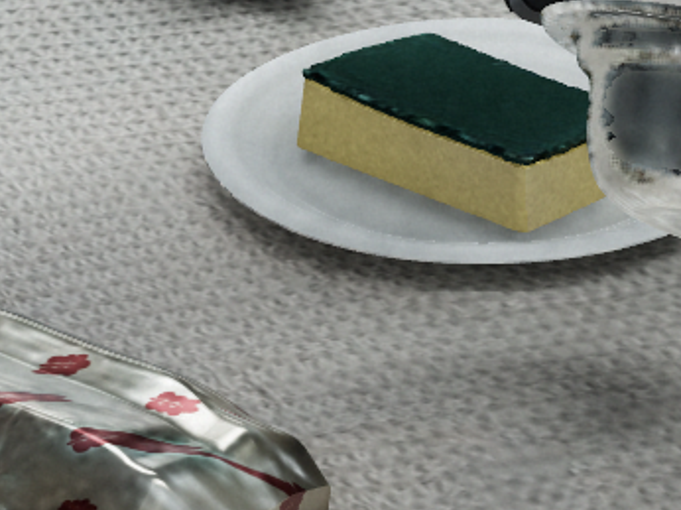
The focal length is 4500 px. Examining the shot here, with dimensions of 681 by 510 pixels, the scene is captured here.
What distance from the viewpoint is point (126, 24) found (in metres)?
1.574

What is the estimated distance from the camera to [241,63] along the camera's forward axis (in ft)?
5.068

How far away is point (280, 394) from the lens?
52.51 inches

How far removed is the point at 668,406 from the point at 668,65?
188 millimetres

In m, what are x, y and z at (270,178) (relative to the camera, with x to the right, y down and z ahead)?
(-0.022, -0.025, 1.445)

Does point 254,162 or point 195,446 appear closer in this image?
point 195,446

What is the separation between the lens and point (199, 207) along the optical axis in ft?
4.742

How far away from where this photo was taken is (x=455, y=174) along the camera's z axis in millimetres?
1426

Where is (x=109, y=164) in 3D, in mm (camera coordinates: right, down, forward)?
(-76, -30, 1472)

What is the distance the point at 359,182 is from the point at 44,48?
154 mm

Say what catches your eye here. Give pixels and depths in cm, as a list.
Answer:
- shiny wrapped package [170,481]: 121.2 cm

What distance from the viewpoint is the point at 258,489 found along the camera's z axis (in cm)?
123.0

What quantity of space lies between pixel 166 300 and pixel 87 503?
183mm

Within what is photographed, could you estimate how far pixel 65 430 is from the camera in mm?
1226

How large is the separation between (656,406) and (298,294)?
0.128m

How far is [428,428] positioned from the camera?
131.6 centimetres
